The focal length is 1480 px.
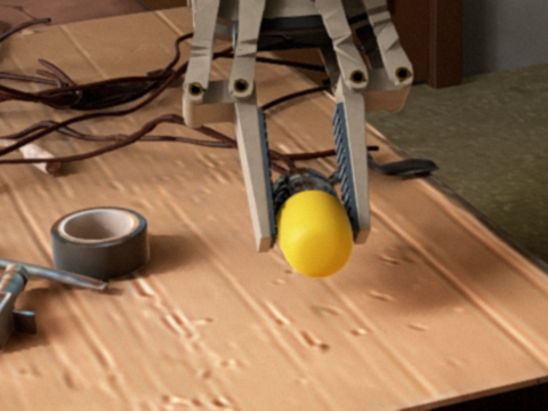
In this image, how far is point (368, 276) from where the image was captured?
0.627m

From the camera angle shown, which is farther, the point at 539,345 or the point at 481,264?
the point at 481,264

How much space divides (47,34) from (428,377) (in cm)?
49.9

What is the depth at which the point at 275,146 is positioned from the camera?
0.768m

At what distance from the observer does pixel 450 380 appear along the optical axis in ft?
1.791

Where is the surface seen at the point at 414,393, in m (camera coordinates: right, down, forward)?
(0.051, 0.068, 0.539)

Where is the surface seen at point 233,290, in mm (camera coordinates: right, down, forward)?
(-17, 36, 620)

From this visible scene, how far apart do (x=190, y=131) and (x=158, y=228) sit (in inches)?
4.90

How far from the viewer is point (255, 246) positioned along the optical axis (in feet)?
2.161

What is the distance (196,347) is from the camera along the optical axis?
22.67 inches

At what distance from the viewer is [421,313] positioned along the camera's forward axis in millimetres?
595

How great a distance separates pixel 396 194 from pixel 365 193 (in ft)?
0.387

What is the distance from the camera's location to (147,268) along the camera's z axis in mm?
642

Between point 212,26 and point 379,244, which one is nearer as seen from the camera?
point 212,26

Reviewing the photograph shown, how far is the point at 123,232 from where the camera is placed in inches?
25.83

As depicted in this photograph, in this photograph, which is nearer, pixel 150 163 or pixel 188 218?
pixel 188 218

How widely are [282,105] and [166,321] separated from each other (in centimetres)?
25.5
